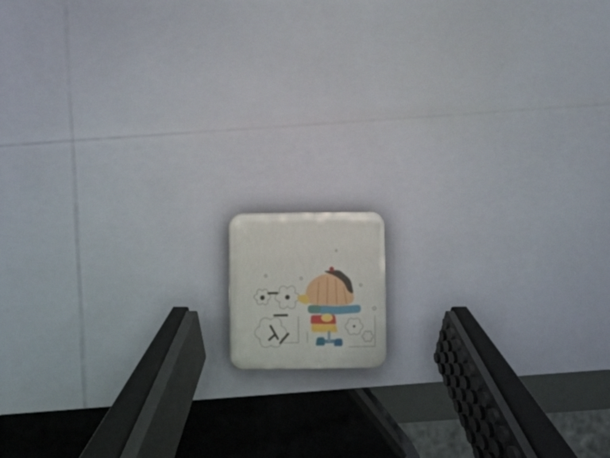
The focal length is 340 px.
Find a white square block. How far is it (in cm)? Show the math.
Location: (306, 277)
Opposite edges: (228, 291), (385, 291)
Span in the image = 385 − 228 = 157 px
Real span ≈ 5.7 cm
Distance from the camera = focal length × real span ÷ span in the image = 340 × 5.7 ÷ 157 = 12.3 cm
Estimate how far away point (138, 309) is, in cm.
12.7
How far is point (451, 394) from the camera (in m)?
0.094
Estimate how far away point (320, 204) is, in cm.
12.8
